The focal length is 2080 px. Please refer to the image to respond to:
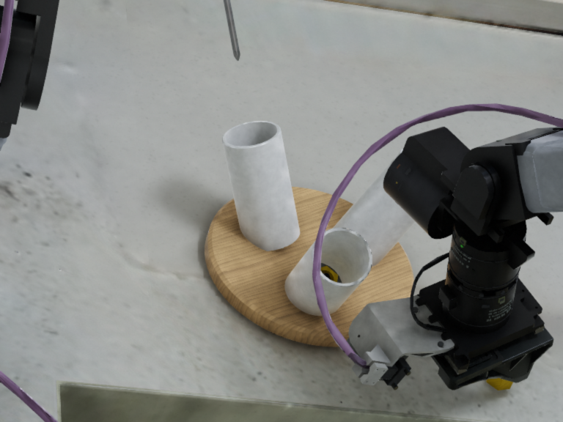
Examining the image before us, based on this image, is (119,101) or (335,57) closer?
(119,101)

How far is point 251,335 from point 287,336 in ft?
0.104

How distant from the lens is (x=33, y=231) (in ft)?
5.919

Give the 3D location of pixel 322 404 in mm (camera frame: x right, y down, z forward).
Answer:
(35, 162, 1741)

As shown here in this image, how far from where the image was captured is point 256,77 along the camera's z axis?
6.730ft

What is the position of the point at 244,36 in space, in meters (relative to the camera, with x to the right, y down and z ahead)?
(-0.037, -0.176, 2.096)

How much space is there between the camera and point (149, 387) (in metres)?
1.704

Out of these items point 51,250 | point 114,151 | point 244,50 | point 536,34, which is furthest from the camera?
point 536,34

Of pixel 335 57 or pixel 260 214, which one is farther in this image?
pixel 335 57

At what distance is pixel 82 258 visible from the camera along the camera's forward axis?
1.796 metres

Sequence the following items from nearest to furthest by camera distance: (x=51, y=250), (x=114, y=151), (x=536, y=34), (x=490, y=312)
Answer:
(x=490, y=312)
(x=51, y=250)
(x=114, y=151)
(x=536, y=34)

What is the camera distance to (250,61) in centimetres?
206.7

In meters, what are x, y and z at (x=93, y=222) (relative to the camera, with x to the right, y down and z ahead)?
(-0.165, 0.010, 1.833)

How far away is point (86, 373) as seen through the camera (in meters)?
1.697

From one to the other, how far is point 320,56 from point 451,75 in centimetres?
14.1

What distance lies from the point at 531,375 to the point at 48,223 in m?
0.444

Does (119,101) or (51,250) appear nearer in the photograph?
(51,250)

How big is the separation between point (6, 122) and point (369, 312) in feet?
1.486

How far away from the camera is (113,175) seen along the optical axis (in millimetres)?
1887

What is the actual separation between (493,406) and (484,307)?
0.157 m

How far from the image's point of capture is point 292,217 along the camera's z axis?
183.8cm

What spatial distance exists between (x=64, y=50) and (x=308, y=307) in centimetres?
39.9

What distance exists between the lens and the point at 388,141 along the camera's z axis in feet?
5.590
